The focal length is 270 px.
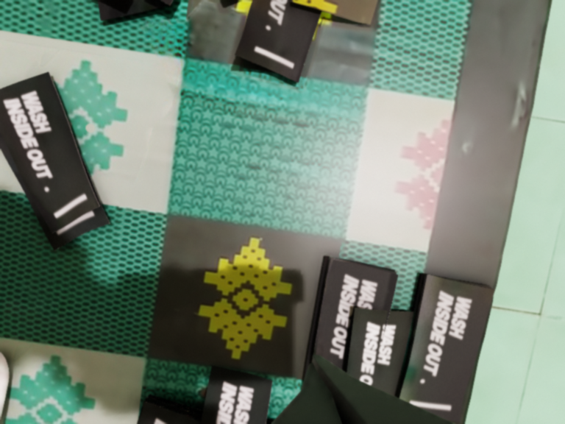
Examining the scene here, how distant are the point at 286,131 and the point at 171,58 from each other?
83 millimetres

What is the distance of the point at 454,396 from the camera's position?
6.67 inches

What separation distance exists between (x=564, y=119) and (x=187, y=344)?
596 millimetres

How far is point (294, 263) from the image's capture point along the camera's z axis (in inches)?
6.81

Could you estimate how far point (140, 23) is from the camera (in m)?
0.164

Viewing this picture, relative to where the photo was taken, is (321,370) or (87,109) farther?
(87,109)

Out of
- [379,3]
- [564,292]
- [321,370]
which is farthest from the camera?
[564,292]

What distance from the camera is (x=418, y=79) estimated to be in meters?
0.166

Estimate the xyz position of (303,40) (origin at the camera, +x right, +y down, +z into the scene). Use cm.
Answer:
(1.2, -10.2, 16.1)

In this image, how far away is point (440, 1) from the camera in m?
0.163

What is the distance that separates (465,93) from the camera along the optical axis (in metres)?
0.167

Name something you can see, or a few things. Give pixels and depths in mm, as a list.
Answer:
- black fabric tag (99, 218): 167 mm
- single black tag (274, 33): 159 mm

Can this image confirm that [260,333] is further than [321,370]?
Yes

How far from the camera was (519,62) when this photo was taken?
6.52 inches

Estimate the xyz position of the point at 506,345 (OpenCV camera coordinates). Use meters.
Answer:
(0.362, 0.216, 0.437)

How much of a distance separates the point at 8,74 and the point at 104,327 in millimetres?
167

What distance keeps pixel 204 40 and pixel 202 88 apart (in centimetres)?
2.8

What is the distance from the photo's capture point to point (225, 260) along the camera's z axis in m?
0.173
